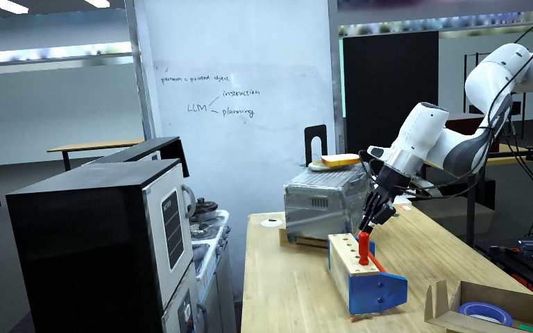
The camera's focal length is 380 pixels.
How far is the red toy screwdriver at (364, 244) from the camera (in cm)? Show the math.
Real size ~ 8.3 cm
Opposite edges: (364, 232), (364, 265)
Apparent size = 265 - 232 = 33 px
Distance = focal length * real size / apparent size = 380 * 8.3 / 33 = 95.6 cm
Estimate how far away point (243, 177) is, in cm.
212.6
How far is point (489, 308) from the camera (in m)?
0.866
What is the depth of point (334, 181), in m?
1.256
